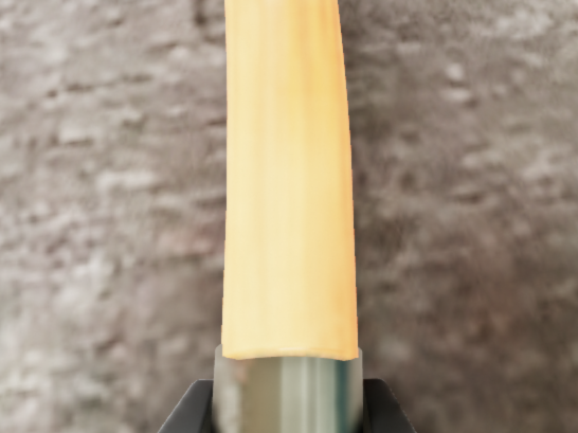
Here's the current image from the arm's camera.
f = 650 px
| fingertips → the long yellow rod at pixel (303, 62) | 49mm |
